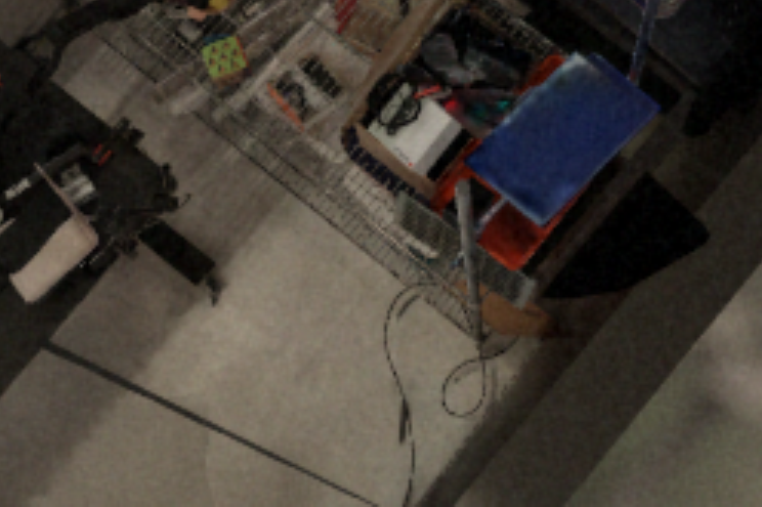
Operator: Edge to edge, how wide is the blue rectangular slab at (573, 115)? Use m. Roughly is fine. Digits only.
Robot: 0.2
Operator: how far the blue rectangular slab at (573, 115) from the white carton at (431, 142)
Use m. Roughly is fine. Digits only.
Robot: 0.3
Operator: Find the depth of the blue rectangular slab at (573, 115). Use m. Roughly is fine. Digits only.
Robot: 3.3
